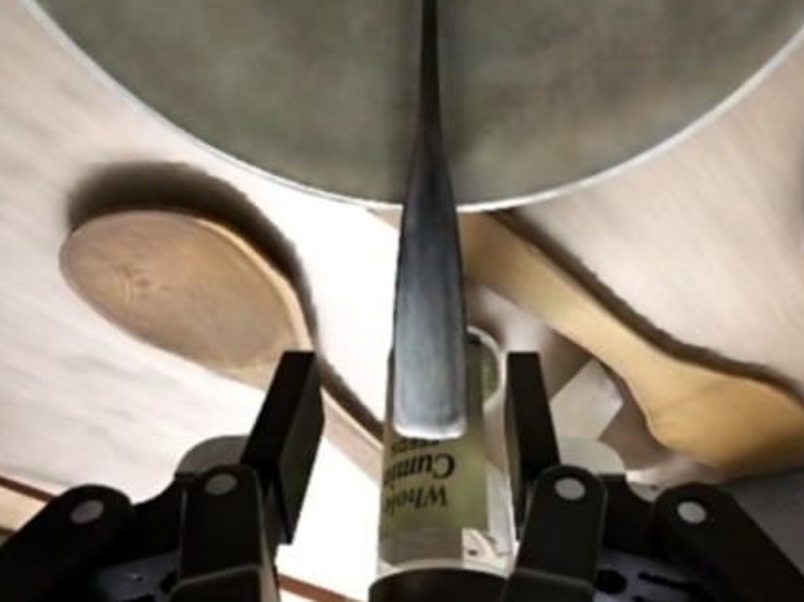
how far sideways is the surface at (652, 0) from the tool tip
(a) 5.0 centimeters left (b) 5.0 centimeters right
b
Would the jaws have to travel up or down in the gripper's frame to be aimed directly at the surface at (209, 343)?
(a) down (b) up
a
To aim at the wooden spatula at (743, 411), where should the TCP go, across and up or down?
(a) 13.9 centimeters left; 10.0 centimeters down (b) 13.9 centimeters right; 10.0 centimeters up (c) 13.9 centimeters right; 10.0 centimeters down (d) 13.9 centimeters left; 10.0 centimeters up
c
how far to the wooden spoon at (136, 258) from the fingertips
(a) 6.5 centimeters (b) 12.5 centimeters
b
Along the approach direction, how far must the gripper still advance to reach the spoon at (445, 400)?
0.8 centimeters.
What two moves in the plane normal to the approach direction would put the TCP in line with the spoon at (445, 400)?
0.7 centimeters right; 1.1 centimeters down.
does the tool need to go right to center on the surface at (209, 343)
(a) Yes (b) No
b
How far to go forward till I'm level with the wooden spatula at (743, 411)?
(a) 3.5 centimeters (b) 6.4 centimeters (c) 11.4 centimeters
c
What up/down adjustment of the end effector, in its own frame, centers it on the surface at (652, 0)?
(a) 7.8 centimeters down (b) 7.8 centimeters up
b
